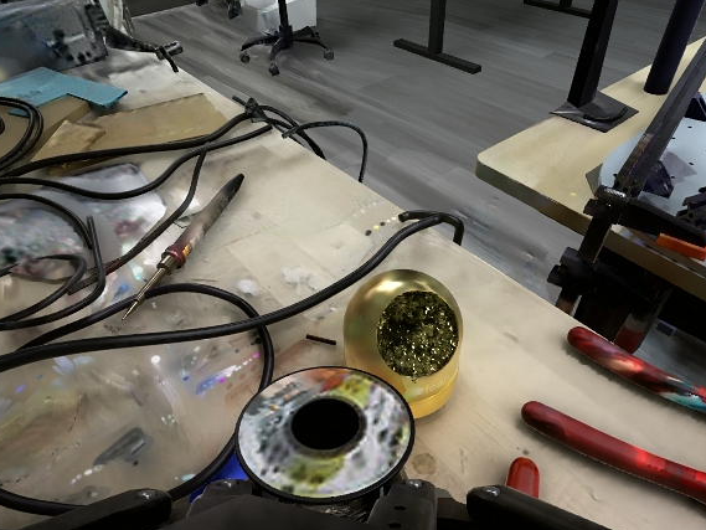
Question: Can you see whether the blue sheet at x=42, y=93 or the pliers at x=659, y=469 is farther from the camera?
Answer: the blue sheet

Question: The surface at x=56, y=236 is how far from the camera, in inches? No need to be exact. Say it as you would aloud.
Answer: sixteen inches

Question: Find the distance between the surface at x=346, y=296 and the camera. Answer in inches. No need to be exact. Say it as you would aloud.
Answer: thirteen inches

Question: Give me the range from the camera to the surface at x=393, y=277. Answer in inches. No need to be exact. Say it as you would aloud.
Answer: ten inches

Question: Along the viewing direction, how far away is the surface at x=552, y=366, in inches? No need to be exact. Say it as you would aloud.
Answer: eleven inches

